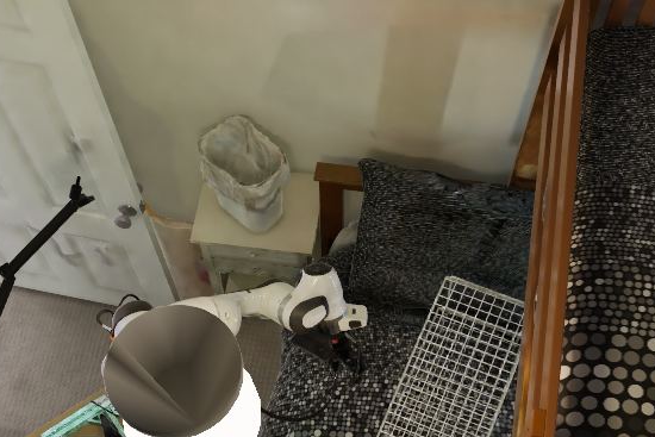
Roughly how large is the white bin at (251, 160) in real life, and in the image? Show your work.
True span ≈ 33.3 cm
Opposite edges: (203, 134), (282, 206)
Span in the image = √((282 - 203)² + (206 - 134)²) = 107 px
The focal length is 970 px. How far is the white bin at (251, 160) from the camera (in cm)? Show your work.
Distance = focal length · true span / span in the image = 970 · 33.3 / 107 = 301.9 cm
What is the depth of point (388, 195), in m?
2.80
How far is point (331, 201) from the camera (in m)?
3.06
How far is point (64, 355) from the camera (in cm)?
376.3
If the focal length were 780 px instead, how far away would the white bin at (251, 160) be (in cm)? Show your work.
Distance = focal length · true span / span in the image = 780 · 33.3 / 107 = 242.7 cm
